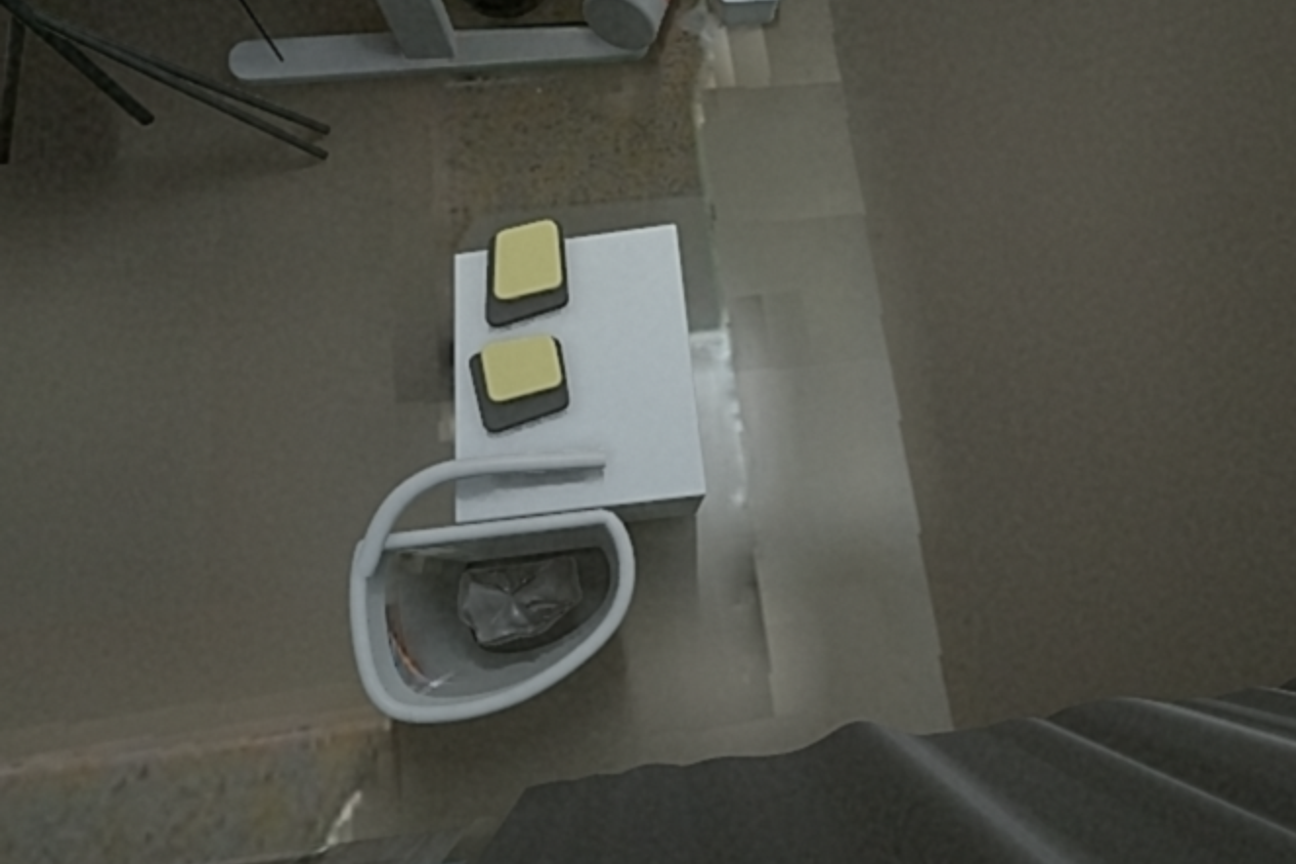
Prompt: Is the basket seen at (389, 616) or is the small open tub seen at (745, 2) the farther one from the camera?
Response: the small open tub

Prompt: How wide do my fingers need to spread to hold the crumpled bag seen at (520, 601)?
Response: Somewhere near 8.6 cm.

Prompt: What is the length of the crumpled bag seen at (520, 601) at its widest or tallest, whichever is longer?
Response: It's 15.4 cm long.

